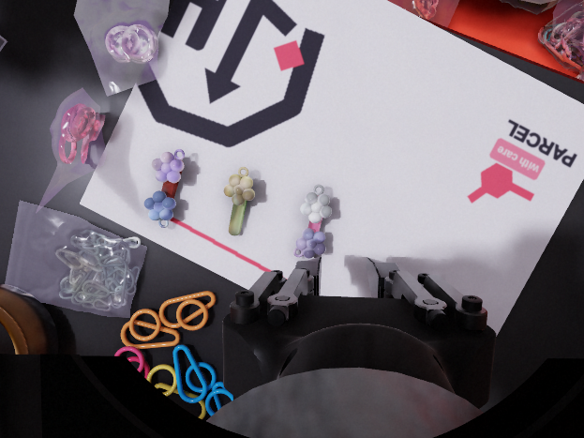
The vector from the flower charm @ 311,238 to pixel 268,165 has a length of 64 millimetres.
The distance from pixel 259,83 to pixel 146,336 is 209 millimetres.
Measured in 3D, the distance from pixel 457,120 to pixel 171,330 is 270 millimetres.
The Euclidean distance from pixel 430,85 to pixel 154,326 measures 278 millimetres.
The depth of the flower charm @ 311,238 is 261 millimetres.
